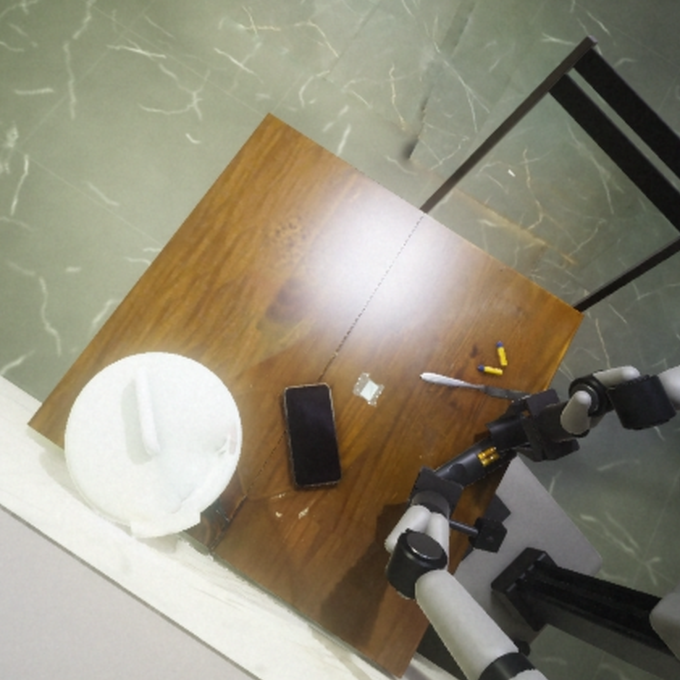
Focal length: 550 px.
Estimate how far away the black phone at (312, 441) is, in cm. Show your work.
Actual span: about 16.7 cm
Edge pixels: (306, 384), (318, 484)
Span in pixels = sqrt((318 - 306)^2 + (484 - 384)^2) = 101 px
Distance = focal length * actual span / span in pixels = 550 * 16.7 / 101 = 90.9 cm
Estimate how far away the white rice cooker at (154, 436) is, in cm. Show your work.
Actual span: about 22.1 cm
Edge pixels: (101, 515), (202, 366)
Span in pixels = sqrt((202 - 101)^2 + (515 - 366)^2) = 180 px
Distance = focal length * actual span / span in pixels = 550 * 22.1 / 180 = 67.5 cm
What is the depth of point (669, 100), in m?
2.175
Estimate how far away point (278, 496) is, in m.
0.925
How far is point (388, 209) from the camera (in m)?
1.074
